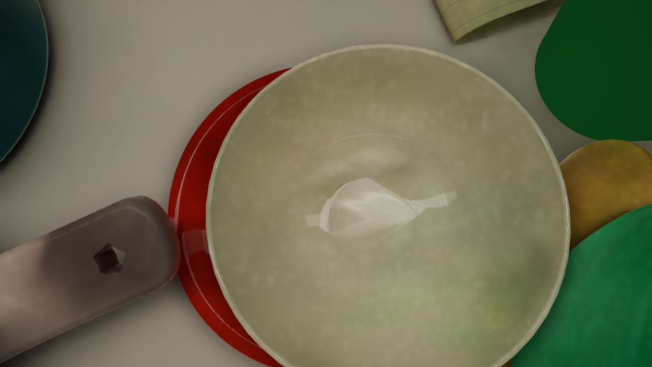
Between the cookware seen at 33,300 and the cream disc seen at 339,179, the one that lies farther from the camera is the cream disc.
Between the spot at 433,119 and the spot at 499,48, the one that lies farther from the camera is the spot at 499,48.
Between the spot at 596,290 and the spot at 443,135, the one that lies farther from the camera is the spot at 443,135.
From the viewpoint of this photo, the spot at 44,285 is 7.8 centimeters away.
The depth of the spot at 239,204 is 9.0 centimeters.
